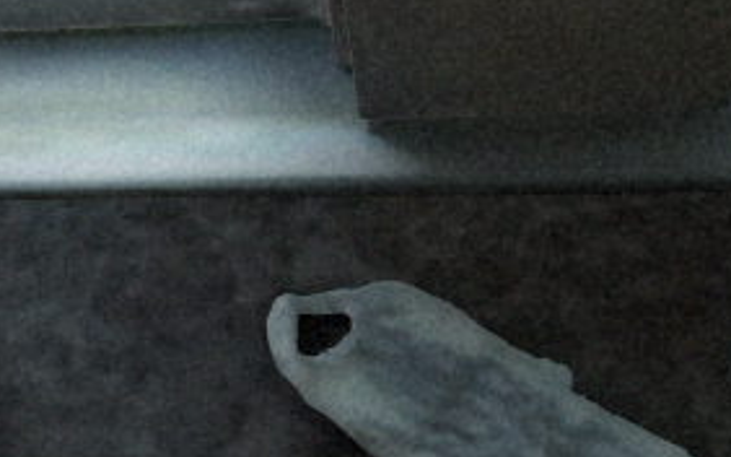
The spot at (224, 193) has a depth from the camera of 0.451 metres.
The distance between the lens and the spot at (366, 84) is 0.446 metres.
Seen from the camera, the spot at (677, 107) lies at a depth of 0.448 metres.
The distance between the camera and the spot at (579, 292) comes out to 0.345 metres.
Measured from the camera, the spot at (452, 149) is 0.451 metres away.
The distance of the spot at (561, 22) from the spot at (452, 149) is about 0.059 metres.
